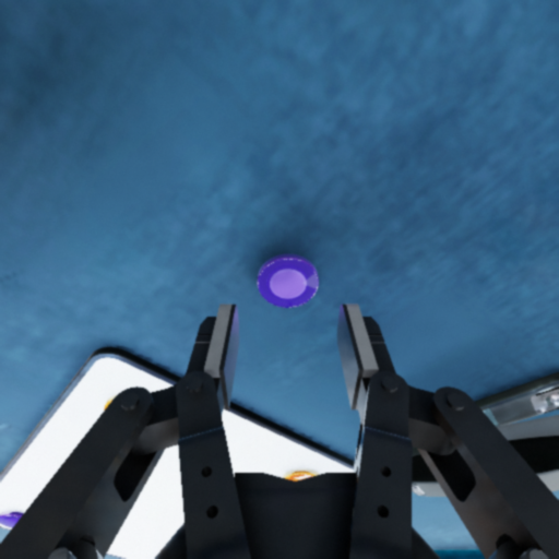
finger-to-purple disc near x=284, y=280 gap (centimeters) = 2.9
gripper tip distance to point x=396, y=58 (centimeters) = 10.7
distance camera to point x=257, y=359 (centimeters) = 21.3
fingertip distance (point x=413, y=202) (centimeters) = 7.6
